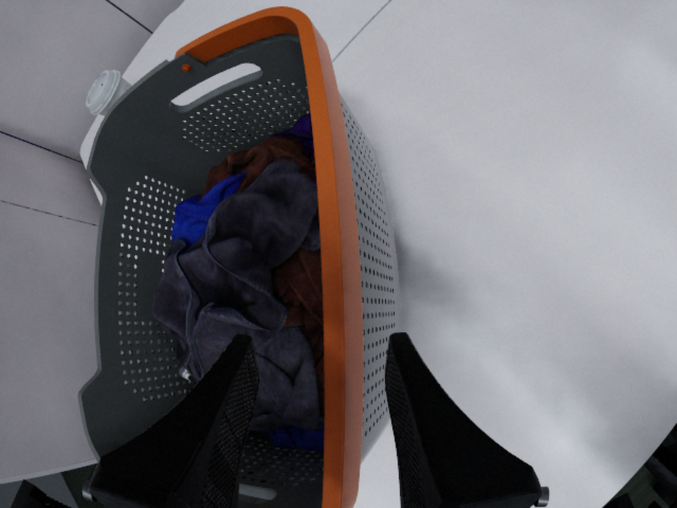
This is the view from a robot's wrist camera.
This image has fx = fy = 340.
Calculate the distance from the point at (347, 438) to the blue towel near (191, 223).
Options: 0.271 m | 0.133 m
0.271 m
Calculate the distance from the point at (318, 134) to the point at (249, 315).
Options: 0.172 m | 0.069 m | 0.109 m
0.172 m
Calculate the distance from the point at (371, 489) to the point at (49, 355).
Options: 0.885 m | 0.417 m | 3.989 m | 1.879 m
0.417 m
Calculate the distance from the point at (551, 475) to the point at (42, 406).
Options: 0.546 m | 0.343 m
0.546 m
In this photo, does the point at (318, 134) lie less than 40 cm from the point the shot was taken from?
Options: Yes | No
Yes
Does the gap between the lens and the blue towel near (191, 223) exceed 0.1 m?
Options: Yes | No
Yes
